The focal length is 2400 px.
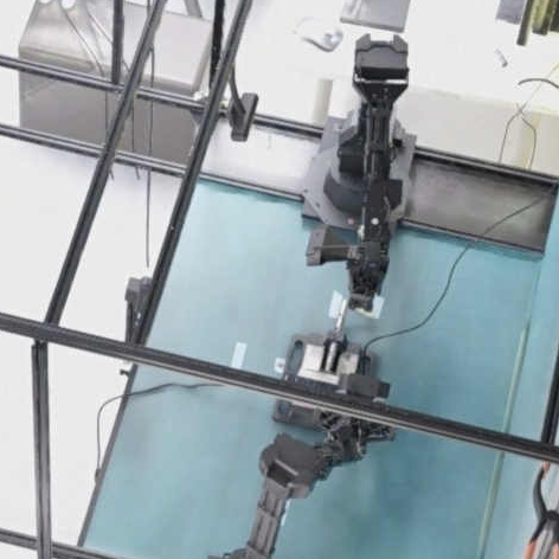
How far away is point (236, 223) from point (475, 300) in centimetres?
48.6

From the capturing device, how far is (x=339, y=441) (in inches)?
160.70

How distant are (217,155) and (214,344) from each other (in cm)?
44.1

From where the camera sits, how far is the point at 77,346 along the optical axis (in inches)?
129.67

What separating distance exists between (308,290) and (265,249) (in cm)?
12.2

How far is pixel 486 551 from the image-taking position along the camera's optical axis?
4.28 metres

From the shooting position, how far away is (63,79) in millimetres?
4804

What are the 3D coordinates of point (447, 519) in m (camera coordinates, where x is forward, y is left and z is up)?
(4.331, -0.302, -0.433)

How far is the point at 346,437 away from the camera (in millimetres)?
4192

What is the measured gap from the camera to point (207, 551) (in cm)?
425.7

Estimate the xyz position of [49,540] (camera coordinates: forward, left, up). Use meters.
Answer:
(3.788, 0.364, -0.413)

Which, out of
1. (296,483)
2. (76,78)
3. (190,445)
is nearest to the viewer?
(296,483)

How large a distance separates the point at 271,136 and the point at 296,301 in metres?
0.39

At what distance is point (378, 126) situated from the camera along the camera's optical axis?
428.3 centimetres

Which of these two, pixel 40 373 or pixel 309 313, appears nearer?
pixel 40 373

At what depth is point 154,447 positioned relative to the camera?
4363 millimetres

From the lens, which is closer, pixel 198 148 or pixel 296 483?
pixel 198 148
